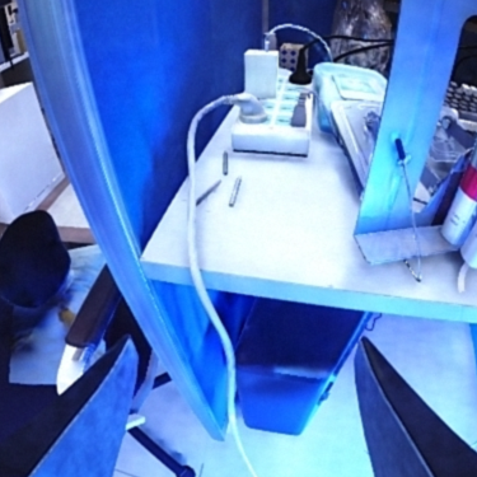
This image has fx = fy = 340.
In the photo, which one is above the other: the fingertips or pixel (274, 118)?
In the photo, pixel (274, 118) is above the fingertips.
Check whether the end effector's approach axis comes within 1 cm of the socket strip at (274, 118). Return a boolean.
False
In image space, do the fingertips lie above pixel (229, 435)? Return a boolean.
True.
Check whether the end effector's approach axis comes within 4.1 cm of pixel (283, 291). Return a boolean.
False
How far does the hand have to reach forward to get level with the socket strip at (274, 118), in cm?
That'd be 34.6 cm.
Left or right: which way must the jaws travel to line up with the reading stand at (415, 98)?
Right, as far as I can tell.
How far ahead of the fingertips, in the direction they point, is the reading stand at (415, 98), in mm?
Still 130 mm.
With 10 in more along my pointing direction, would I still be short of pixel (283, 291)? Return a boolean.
False
